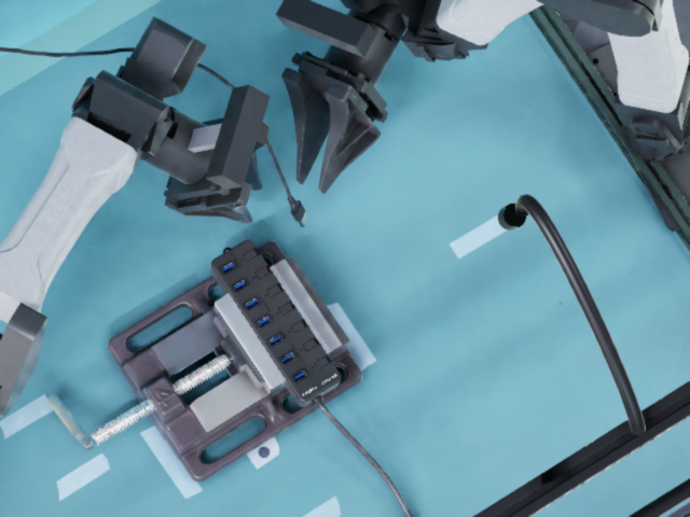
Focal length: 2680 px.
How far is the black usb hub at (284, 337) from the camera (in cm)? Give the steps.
Physical span ≈ 17.0 cm
Edge pixels: (225, 247), (322, 395)
Span in the image = sqrt((322 - 225)^2 + (395 - 247)^2) = 177 px
Distance = focal length * physical span / span in the image = 2680 * 17.0 / 177 = 257.4 cm
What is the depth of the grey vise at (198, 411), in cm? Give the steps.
Physical span ≈ 16.5 cm
Edge pixels: (140, 319), (231, 464)
Span in the image = sqrt((231 - 140)^2 + (464 - 319)^2) = 171 px
Distance = focal length * physical span / span in the image = 2680 * 16.5 / 171 = 258.6 cm
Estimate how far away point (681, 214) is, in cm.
265.5
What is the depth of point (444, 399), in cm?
259.9
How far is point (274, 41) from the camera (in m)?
2.67
